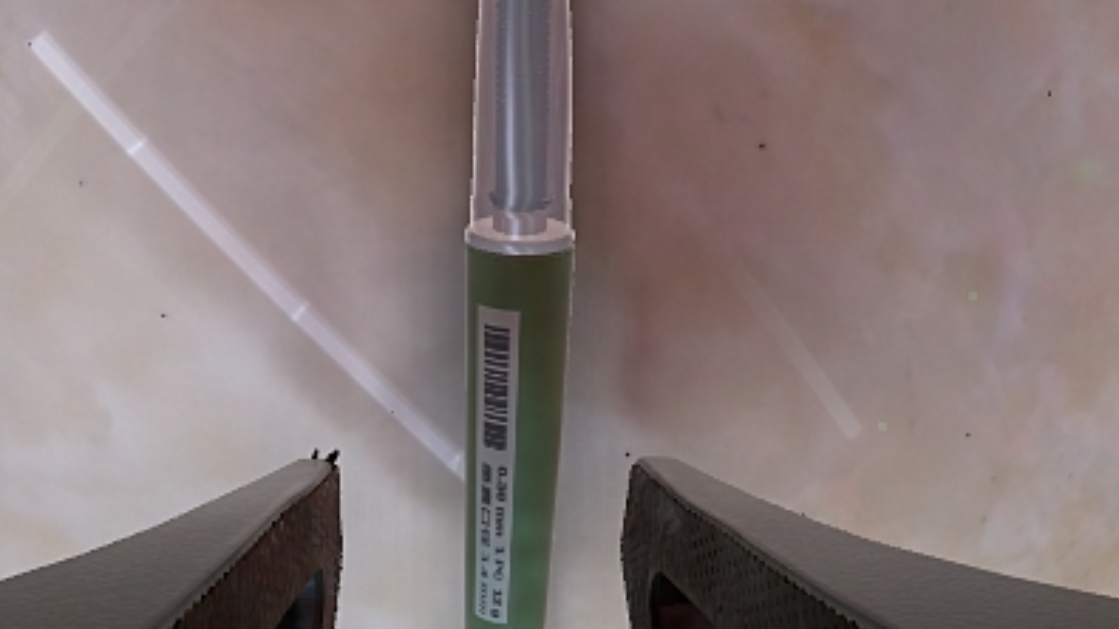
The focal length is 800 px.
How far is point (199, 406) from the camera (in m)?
0.10
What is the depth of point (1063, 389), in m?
0.10
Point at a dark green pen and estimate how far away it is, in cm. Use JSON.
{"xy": [508, 556], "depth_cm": 9.3}
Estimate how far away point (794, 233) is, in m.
0.09
